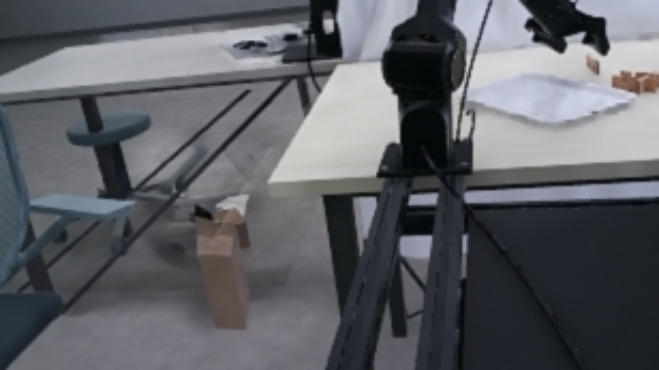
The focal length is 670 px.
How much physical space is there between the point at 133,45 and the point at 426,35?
164.6cm

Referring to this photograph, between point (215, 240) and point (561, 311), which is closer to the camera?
point (561, 311)

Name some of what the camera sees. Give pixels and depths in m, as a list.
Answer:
- white tray (525, 101): 1.170 m

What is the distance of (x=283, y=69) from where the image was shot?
1704 mm

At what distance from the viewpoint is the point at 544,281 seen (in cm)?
65.5

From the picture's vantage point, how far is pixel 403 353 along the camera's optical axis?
5.817 feet

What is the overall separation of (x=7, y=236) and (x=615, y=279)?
1.037 m

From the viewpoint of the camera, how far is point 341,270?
1080 mm

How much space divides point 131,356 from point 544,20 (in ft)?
4.709

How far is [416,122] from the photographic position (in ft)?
2.781

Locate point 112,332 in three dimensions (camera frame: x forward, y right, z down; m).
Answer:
(2.058, -0.661, 0.450)

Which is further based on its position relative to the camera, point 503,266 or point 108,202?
point 108,202

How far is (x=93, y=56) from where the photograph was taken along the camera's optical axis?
7.234ft

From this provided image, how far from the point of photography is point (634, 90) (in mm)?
1158

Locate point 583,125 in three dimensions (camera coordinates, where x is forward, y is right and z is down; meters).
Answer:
(1.040, 0.395, -0.093)

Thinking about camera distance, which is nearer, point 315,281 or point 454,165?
point 454,165

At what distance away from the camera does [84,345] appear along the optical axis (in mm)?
2014

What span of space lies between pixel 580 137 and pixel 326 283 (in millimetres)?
1284
